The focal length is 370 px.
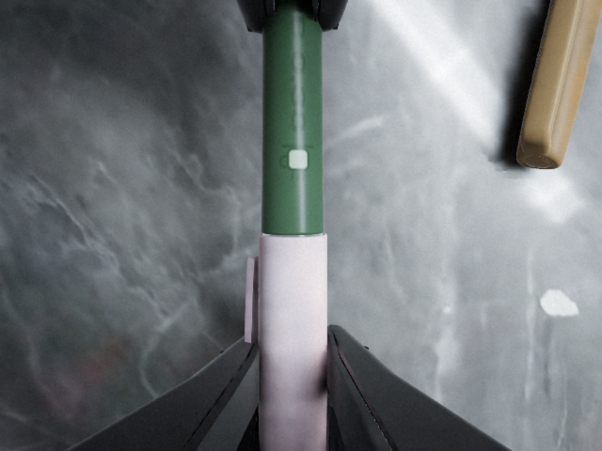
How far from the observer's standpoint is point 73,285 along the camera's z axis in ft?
0.404

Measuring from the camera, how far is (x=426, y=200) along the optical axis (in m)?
0.122

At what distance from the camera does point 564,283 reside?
12.6 cm

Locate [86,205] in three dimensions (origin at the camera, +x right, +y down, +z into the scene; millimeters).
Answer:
(-70, -7, 121)

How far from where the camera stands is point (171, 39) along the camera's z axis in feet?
0.379

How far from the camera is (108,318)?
0.125 meters

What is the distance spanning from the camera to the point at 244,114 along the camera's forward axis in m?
0.118

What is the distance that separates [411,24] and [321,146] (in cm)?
7.5

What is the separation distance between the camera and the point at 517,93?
119mm

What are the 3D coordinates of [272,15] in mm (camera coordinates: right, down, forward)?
(-5, -36, 64)

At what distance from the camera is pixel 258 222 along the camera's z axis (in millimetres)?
122

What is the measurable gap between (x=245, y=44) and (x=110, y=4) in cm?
4.3

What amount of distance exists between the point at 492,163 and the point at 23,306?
162 millimetres
